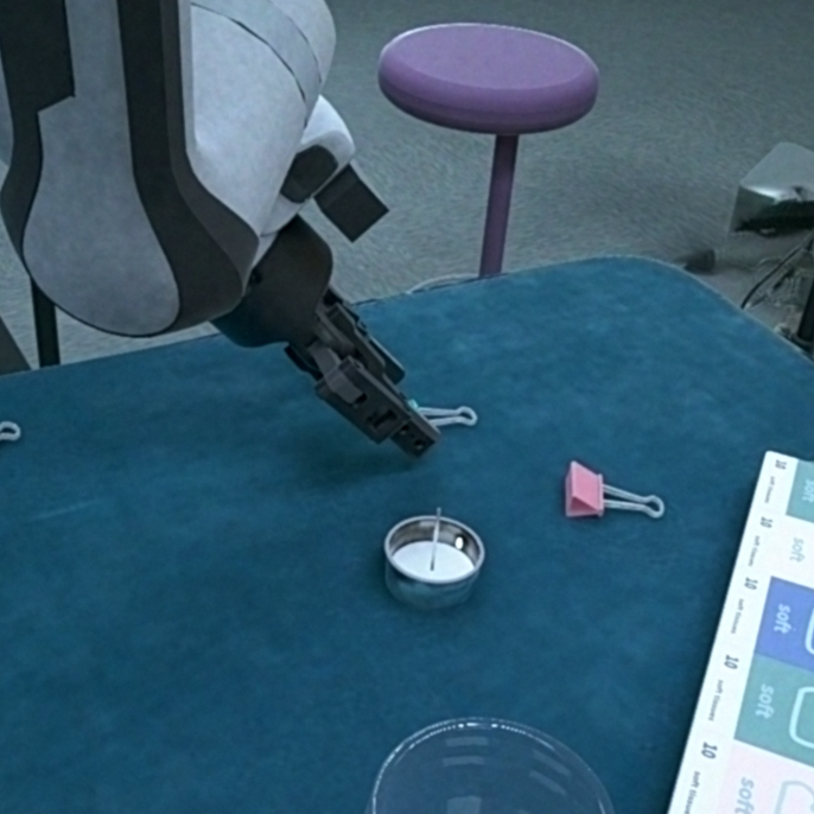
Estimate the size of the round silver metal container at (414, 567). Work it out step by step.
Actual span ≈ 4.9 cm
Edges: (385, 560), (482, 560)
Span in pixels = 482 − 385 = 97 px
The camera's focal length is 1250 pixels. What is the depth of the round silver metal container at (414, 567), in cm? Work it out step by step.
Depth = focal length × actual span / span in pixels = 1250 × 4.9 / 97 = 63.1 cm
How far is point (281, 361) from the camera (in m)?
0.817
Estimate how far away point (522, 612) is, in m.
0.633
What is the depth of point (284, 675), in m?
0.589
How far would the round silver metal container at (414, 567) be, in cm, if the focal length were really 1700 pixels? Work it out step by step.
Depth = focal length × actual span / span in pixels = 1700 × 4.9 / 97 = 85.9 cm
